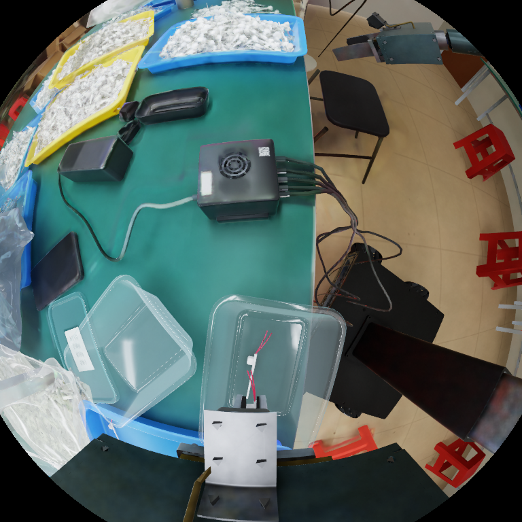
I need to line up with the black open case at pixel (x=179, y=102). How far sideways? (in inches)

Left: 4.5 in.

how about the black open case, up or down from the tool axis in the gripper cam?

Up.

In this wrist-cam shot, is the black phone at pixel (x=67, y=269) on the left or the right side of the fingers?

Left.

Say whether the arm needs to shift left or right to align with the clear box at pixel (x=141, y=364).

Left.

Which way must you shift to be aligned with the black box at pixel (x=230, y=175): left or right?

Left.

